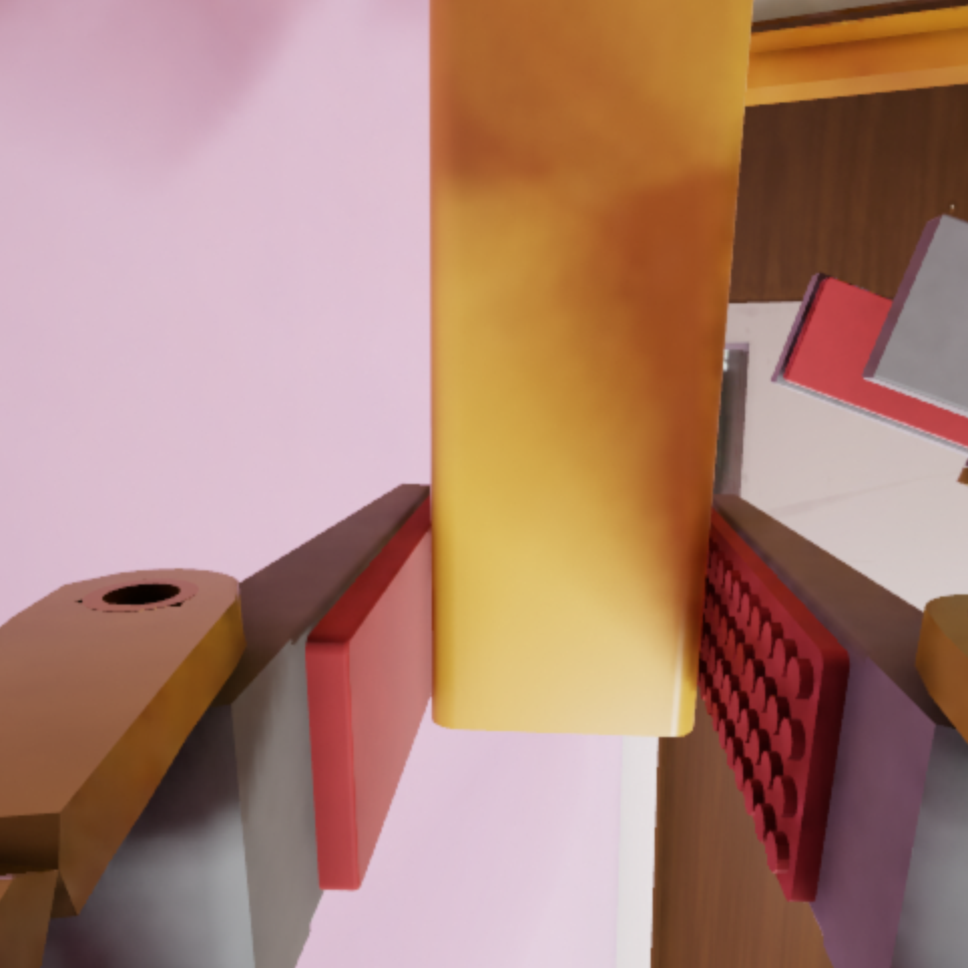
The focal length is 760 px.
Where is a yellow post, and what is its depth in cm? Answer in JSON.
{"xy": [635, 199], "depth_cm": 7.7}
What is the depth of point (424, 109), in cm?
35.7
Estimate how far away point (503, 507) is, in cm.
8.6
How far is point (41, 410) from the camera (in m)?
0.179
